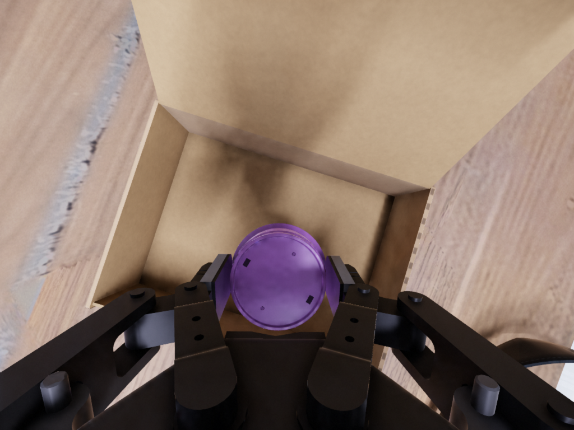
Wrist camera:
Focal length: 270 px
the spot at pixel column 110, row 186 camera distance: 0.237 m
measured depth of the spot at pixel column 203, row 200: 0.236 m
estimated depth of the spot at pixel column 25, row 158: 0.237 m
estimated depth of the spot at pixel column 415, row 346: 0.100 m
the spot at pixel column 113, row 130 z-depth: 0.239 m
